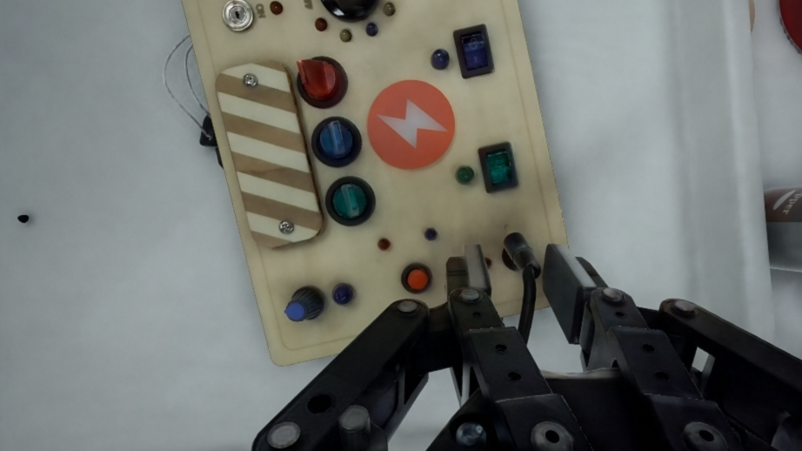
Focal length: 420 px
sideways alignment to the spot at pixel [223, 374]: left by 0.149 m
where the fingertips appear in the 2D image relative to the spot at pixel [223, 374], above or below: above
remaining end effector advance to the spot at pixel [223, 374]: 0.033 m
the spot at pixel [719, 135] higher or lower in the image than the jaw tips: higher
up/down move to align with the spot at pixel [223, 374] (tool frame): down by 0.084 m
